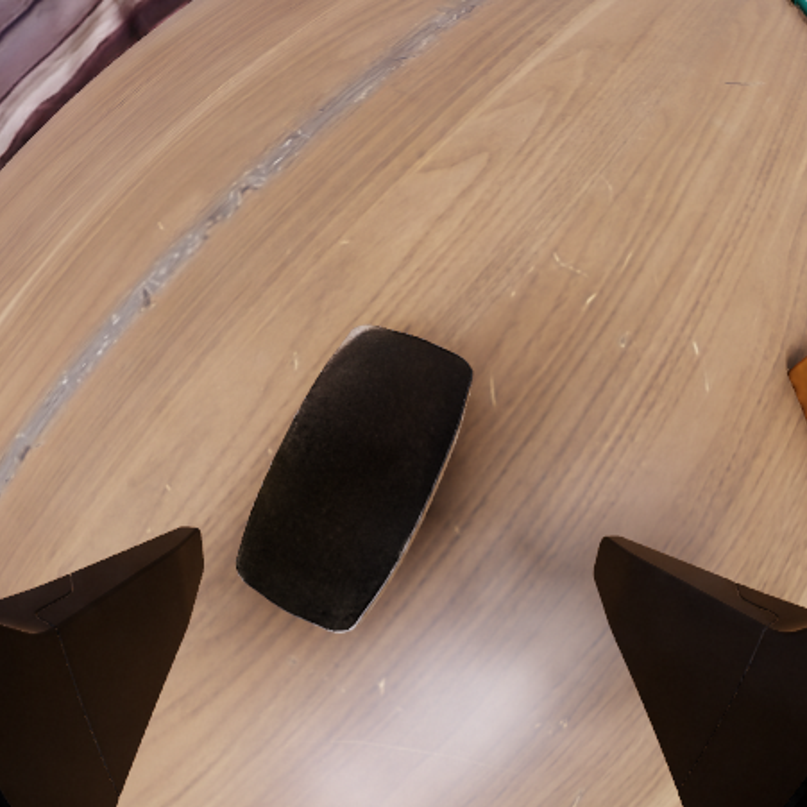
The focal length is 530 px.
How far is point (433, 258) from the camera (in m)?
0.239
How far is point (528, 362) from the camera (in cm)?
21.5
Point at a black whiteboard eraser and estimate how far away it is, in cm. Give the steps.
Pixel: (301, 532)
Endpoints: (287, 611), (424, 338)
Size in pixels = √((424 − 287)² + (611 − 338)²) = 305 px
Real size ≈ 11.3 cm
Distance from the camera = focal length × real size ÷ size in pixels = 530 × 11.3 ÷ 305 = 19.6 cm
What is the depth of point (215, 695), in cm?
20.5
